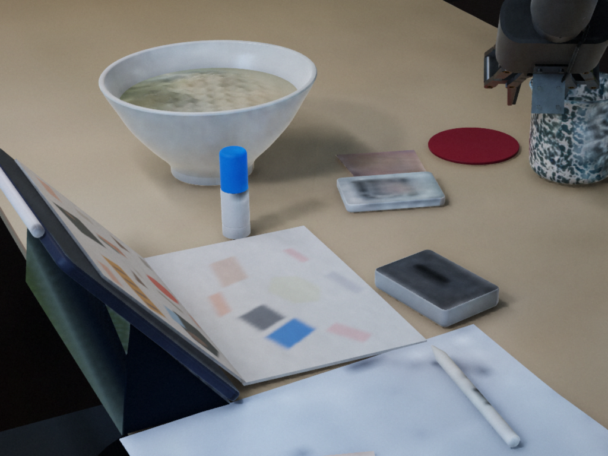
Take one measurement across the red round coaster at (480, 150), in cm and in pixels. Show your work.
True size ≈ 9.2 cm
Opposite edges: (428, 146), (519, 146)
Size in pixels = 519 - 428 = 91 px
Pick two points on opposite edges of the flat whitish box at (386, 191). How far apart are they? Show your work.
True size ≈ 9.4 cm
Opposite edges: (340, 195), (440, 187)
Size in pixels = √((440 - 340)² + (195 - 187)²) = 100 px
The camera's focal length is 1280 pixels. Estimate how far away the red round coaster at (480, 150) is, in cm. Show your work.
Distance from the camera = focal length · true size / size in pixels = 1280 · 9.2 / 91 = 129.4 cm
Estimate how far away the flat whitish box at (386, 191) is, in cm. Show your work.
Distance from the camera = focal length · true size / size in pixels = 1280 · 9.4 / 100 = 120.3 cm
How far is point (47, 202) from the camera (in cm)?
92.4
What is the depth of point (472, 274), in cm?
102.6
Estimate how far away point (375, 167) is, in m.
1.254
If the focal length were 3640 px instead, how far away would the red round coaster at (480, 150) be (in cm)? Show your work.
Distance from the camera = focal length · true size / size in pixels = 3640 · 9.2 / 91 = 368.0 cm
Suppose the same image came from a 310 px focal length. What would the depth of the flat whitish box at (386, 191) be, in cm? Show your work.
Distance from the camera = focal length · true size / size in pixels = 310 · 9.4 / 100 = 29.1 cm
